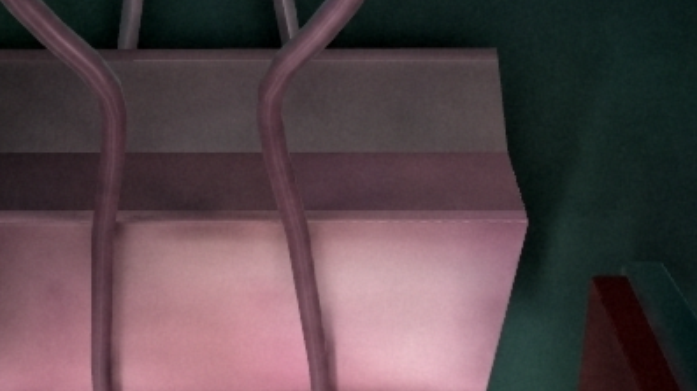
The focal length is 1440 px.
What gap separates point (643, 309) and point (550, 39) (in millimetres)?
27

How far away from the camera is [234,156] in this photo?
0.401ft

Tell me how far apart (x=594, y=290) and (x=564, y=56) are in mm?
23

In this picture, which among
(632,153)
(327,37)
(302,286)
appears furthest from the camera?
(632,153)

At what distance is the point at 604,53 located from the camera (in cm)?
13.5

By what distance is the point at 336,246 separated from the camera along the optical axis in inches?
4.56

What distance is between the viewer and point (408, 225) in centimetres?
11.4

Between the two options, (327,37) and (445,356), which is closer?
(327,37)

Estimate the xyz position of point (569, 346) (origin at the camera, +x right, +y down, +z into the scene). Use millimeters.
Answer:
(24, 16, 155)

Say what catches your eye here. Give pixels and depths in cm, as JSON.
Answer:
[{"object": "pink binder clip", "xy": [222, 223], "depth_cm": 11.3}]

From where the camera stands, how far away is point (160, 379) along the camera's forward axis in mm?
133

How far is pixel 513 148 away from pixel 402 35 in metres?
0.017

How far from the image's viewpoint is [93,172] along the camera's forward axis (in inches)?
4.70

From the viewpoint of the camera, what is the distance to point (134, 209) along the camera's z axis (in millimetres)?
114

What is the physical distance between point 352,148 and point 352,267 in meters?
0.011

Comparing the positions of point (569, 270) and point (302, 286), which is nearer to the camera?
point (302, 286)

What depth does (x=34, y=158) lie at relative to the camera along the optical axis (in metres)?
0.121

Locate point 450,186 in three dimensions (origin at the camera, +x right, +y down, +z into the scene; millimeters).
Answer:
(8, -1, 119)
